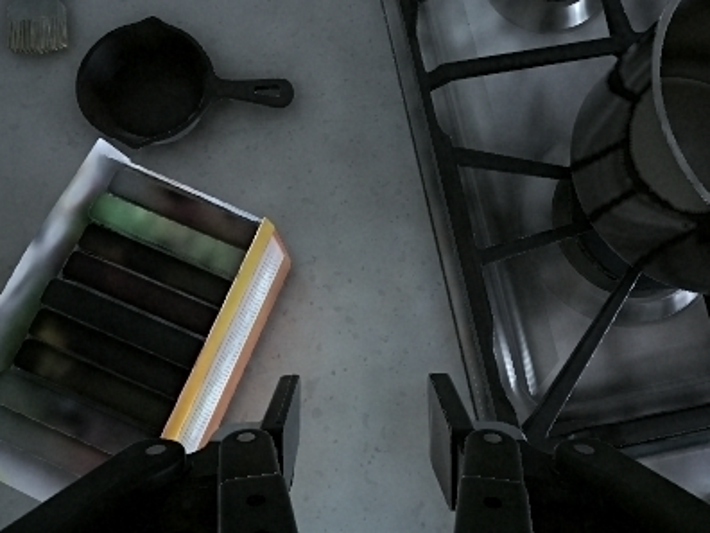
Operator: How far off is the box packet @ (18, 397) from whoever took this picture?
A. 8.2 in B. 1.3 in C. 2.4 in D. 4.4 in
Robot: A
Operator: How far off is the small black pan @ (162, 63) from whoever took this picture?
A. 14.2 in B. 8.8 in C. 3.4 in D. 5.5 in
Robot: A
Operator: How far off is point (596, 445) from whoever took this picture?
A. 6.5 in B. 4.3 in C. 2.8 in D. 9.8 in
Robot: B
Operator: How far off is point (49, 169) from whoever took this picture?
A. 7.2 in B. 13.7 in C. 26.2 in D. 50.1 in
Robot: B
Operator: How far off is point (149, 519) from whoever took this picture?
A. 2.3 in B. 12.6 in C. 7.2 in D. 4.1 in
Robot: D
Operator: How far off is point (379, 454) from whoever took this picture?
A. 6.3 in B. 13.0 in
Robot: B
